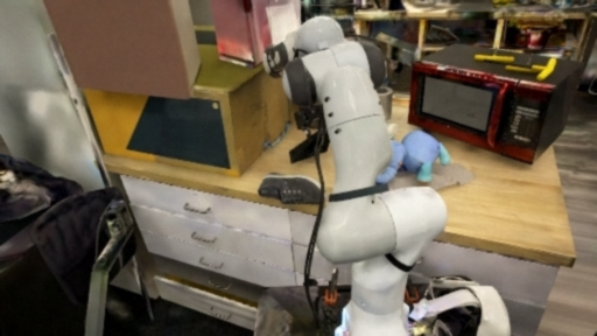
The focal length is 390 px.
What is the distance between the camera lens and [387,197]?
2.312 feet

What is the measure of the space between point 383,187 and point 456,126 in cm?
90.0

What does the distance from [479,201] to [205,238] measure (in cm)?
101.7

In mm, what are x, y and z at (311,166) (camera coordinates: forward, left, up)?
(1436, -49, 6)

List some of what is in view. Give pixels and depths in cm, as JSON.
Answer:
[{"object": "drawer", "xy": [182, 254], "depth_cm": 170.7}, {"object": "red microwave", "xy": [506, 126], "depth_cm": 130.0}, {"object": "white curved shell", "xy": [469, 302], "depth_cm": 89.0}]

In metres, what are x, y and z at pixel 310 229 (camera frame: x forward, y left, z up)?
(1.308, -0.041, -0.205)

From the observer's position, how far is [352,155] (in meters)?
0.687

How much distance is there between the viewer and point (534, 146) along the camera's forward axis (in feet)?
4.124

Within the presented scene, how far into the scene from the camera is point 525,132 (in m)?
1.260

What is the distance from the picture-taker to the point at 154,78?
122.2cm

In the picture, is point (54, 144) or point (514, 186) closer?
point (514, 186)

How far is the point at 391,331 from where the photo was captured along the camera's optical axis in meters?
0.793

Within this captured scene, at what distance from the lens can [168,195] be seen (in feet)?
5.019

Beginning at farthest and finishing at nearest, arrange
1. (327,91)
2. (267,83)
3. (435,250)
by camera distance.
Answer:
(267,83) → (435,250) → (327,91)

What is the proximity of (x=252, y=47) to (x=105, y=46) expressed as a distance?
1.536ft

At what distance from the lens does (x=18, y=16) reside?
1.376m

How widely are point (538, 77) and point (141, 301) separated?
2.063 metres

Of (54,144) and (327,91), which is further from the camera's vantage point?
(54,144)
